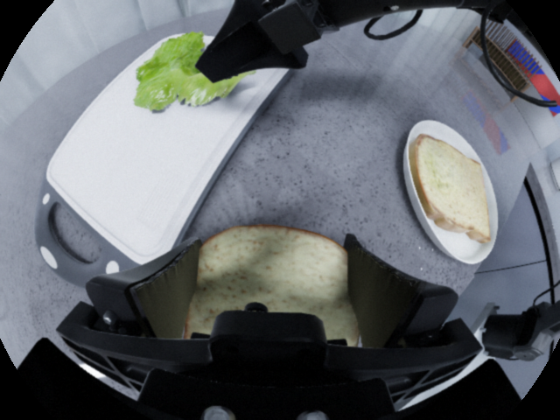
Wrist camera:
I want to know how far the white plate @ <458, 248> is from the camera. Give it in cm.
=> 17.5
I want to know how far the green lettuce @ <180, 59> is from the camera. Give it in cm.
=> 18.9
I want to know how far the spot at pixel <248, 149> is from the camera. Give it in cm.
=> 18.5
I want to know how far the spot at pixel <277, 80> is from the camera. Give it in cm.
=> 20.7
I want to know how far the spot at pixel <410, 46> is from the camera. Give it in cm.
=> 32.3
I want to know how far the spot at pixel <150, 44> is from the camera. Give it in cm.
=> 23.5
